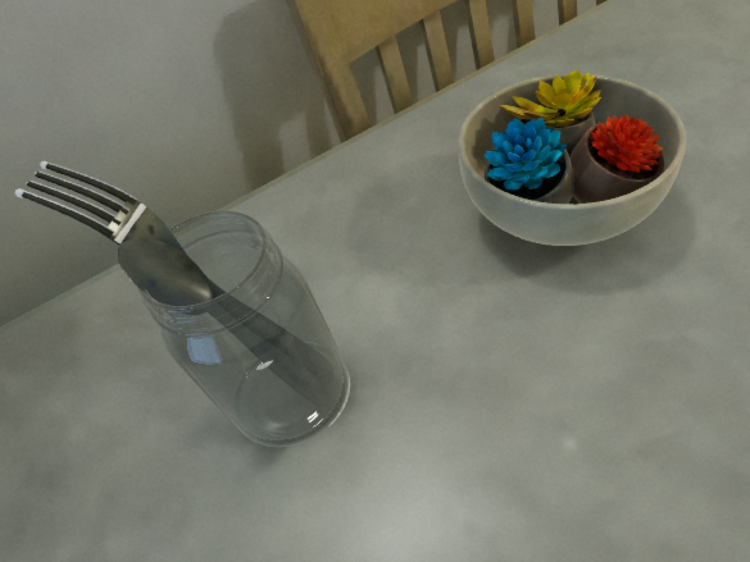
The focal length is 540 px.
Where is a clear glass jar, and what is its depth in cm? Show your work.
Position in the image: (245, 350)
Endpoints: (189, 376), (306, 280)
Size in pixels = √((306 − 189)² + (376 − 280)²) = 151 px
Actual size ≈ 7.6 cm
Depth = focal length × actual size ÷ size in pixels = 540 × 7.6 ÷ 151 = 27.2 cm
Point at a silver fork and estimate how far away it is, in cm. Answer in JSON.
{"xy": [140, 218], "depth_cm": 25.4}
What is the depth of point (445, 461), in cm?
31.9
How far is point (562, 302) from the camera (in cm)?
37.6
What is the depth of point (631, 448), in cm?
30.8
